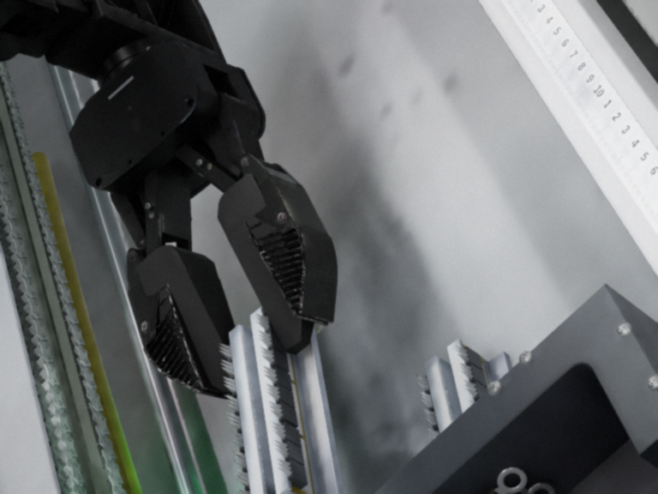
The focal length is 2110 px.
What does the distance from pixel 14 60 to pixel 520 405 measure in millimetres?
867

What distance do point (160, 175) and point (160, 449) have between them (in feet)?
0.641

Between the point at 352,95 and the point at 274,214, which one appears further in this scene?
the point at 352,95

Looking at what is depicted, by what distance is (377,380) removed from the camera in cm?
106.7

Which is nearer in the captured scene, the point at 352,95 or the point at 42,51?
the point at 42,51

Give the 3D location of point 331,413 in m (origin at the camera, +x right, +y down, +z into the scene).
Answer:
(0.002, 0.085, 1.080)

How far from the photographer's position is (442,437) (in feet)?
2.526

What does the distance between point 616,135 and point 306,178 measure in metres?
0.376

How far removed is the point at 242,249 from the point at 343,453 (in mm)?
127

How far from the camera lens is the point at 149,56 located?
1042mm

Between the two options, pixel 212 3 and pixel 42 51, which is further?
pixel 212 3

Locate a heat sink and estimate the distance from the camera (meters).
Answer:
[276,447], 0.935 meters

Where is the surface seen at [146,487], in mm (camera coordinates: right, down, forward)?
(-100, 132, 1165)

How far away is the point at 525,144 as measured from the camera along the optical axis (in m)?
1.074

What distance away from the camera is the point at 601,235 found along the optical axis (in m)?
1.001

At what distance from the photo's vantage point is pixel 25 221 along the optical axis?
1225 millimetres

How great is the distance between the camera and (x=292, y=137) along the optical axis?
4.036 ft

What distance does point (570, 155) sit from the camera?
1045 millimetres
